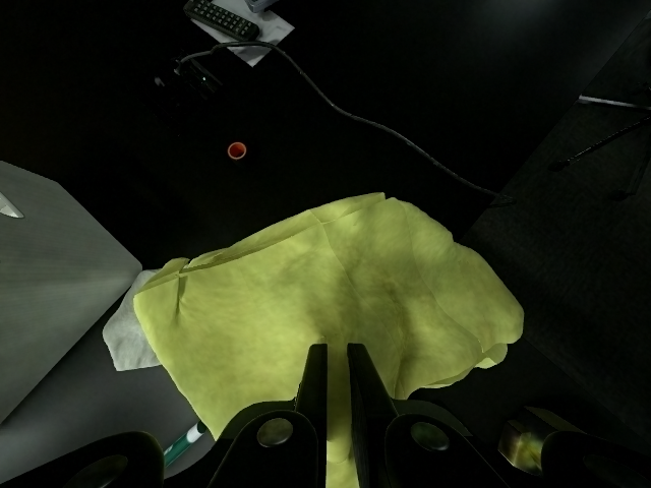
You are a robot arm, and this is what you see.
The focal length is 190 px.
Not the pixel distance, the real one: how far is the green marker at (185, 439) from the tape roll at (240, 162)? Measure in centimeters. Approximately 45.0 centimetres
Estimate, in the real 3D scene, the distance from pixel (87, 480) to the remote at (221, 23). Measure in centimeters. Approximately 64.3 centimetres
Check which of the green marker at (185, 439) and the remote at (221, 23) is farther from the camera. The remote
